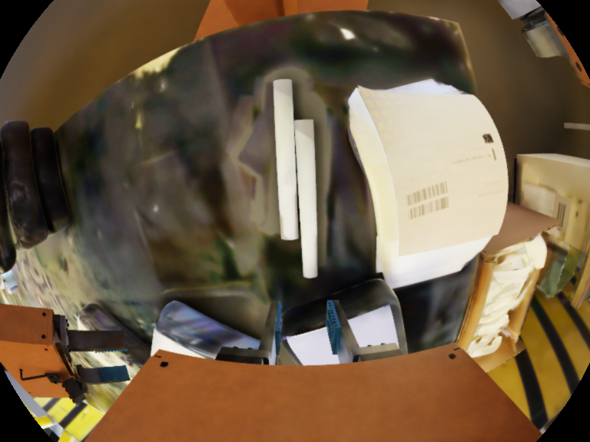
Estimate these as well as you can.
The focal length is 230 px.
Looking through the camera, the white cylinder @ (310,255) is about 22 cm away.
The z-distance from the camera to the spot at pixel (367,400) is 6 cm.
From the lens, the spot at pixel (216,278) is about 24 cm away.
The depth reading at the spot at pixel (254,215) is 22 cm.
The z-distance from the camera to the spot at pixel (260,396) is 7 cm.
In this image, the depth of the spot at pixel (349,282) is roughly 24 cm.
